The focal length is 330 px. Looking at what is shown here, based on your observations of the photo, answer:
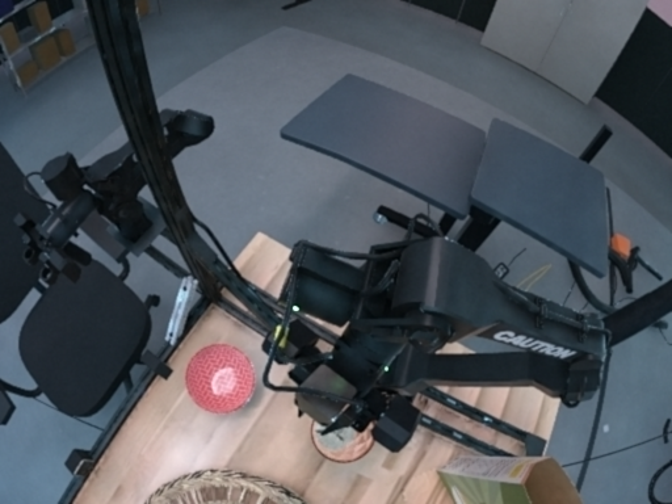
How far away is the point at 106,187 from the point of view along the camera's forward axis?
480 mm

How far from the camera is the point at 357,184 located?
1.894 metres

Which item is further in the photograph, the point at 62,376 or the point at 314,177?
the point at 314,177

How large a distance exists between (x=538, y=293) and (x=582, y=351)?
5.640ft

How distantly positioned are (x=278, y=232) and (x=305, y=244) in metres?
1.429

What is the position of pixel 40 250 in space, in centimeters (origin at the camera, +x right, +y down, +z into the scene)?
(-53.7, -0.4, 44.0)

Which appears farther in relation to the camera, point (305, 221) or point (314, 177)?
point (314, 177)

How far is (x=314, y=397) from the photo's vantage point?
27.0 cm

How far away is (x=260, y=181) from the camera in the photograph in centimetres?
182.2

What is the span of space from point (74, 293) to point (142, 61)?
1.042 metres

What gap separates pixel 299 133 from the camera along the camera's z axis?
0.983 m

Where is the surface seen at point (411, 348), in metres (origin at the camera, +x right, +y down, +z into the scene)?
(0.105, 0.134, 0.445)

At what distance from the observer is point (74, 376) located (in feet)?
2.474

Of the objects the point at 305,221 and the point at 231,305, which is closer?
the point at 231,305

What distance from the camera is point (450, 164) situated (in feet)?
3.269

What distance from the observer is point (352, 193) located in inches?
72.95

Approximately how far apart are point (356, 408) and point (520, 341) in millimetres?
149

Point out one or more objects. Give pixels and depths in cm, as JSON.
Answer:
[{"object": "round woven placemat", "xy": [217, 478], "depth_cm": 45.3}]
